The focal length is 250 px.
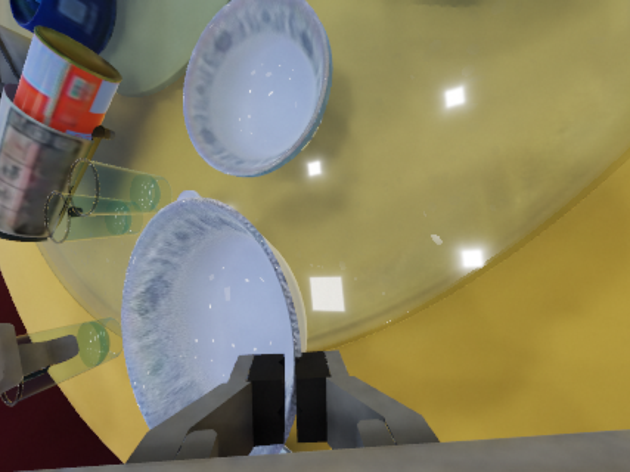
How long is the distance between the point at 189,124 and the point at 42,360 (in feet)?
0.656

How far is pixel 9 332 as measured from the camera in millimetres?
132

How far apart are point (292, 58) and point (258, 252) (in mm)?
146

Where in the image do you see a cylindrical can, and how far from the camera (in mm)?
(67, 81), 238 mm

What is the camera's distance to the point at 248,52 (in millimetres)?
188

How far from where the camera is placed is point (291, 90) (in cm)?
19.3

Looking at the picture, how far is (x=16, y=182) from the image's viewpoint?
0.271m

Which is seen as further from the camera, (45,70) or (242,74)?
(45,70)

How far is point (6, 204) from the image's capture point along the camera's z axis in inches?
11.15

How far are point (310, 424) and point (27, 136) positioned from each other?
0.376 meters

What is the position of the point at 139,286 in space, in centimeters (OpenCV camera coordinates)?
(-9.5, 2.8, 13.4)

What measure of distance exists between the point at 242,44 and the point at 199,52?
0.031 meters

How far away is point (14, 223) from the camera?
297mm

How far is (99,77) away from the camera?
0.249 metres

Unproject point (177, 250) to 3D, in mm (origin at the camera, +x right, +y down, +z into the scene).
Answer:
(-75, 8, 136)

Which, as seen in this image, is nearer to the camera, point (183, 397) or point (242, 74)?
point (183, 397)

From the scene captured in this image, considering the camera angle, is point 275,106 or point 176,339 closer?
point 176,339

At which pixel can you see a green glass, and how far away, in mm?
[104,198], 210 mm

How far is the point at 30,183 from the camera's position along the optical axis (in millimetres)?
276
